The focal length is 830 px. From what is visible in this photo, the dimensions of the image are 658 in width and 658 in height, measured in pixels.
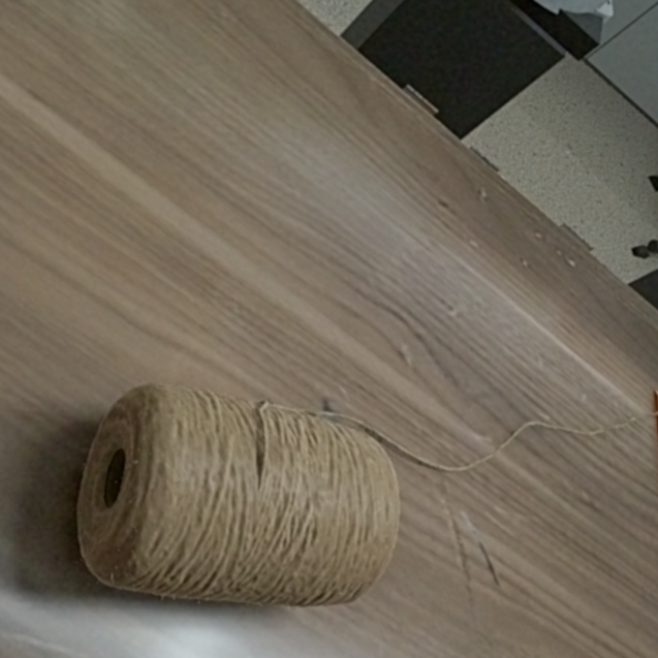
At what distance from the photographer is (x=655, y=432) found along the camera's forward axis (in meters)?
0.56

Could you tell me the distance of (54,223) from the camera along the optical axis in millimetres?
364

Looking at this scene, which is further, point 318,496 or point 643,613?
point 643,613

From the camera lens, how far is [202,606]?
33.9cm

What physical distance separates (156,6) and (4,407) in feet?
0.82

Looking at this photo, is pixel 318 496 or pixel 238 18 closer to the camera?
pixel 318 496

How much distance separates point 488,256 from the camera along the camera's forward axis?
535 mm

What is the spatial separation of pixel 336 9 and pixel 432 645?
6.129 feet

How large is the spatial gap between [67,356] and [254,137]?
175mm

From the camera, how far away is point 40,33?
39.8 centimetres

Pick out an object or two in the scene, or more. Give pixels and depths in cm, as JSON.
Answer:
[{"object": "brown twine", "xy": [151, 535], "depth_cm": 27.3}]

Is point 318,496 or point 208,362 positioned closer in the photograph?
point 318,496

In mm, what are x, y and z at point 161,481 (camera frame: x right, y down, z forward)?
(-54, 49, 273)

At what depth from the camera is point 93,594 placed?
0.32 m

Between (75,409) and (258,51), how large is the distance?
0.26 meters

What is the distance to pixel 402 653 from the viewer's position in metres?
0.39

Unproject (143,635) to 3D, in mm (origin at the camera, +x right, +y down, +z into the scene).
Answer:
(-70, 115, 322)

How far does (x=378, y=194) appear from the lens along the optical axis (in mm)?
497
